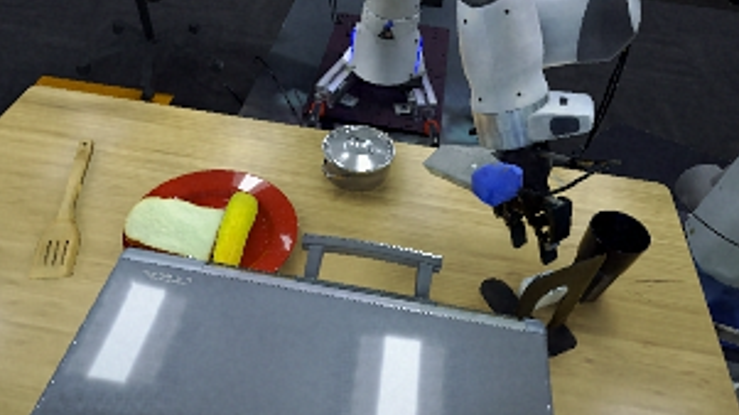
Input: Is the yellow corn seen at (234,229) in front of the silver pot lid seen at (379,153), as seen from the camera?
Output: yes
Input: Is the surface at (165,232) in front of the black stand seen at (519,308), as seen from the camera?
Output: no
Input: Is the surface at (30,281) in front of the surface at (440,219), as seen from the camera?
Output: yes
